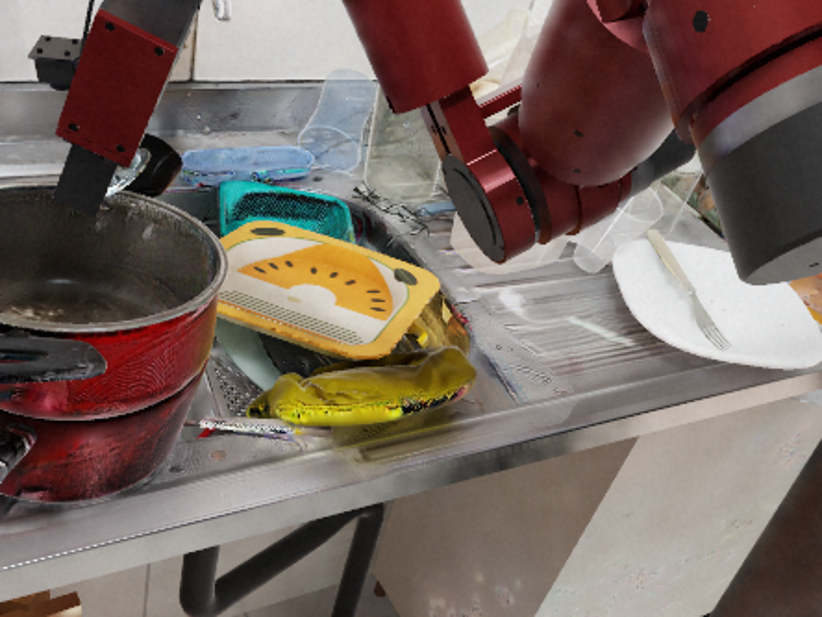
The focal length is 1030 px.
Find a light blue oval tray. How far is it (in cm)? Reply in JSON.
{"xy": [202, 171], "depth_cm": 103.3}
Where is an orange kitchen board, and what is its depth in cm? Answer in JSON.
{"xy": [276, 275], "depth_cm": 98.0}
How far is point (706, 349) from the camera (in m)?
1.03
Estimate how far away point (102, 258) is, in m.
0.76
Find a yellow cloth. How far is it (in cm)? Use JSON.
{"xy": [317, 404], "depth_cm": 78.7}
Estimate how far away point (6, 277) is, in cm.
73.6
